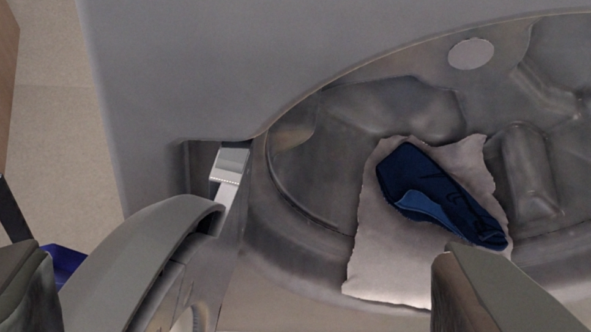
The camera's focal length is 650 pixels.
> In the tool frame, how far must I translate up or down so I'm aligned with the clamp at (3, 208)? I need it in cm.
10 cm down
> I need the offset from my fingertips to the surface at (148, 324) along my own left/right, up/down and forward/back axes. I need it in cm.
3 cm left; 6 cm down; 6 cm forward
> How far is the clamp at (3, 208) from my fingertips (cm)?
26 cm
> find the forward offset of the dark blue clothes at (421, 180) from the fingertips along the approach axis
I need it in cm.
32 cm
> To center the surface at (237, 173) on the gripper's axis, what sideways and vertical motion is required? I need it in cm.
1 cm left; 6 cm down
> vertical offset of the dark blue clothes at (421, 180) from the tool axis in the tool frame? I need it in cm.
15 cm down
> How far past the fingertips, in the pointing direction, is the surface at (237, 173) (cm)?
16 cm
